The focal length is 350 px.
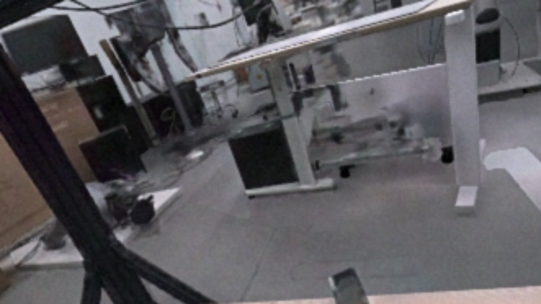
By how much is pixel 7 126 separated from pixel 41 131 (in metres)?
0.073

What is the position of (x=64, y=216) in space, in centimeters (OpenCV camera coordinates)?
(-58.2, 19.0, 100.1)

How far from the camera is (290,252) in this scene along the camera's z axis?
1.315 m

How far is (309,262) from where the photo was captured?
1222mm

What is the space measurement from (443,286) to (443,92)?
66.6cm

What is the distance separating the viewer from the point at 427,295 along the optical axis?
0.205 metres

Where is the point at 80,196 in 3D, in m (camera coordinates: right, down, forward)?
(-0.551, 0.138, 1.033)

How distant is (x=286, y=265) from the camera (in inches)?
49.04

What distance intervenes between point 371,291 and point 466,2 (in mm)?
907

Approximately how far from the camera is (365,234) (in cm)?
127.4

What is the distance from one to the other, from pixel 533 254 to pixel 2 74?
4.962 feet

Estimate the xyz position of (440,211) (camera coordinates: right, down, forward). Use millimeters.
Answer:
(650, 231, 1263)

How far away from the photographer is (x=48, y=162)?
3.179 ft

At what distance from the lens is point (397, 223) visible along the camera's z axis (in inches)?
50.31

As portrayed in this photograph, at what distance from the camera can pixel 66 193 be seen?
0.995 meters

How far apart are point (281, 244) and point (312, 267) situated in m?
0.221

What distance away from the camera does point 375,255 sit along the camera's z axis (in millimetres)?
1147
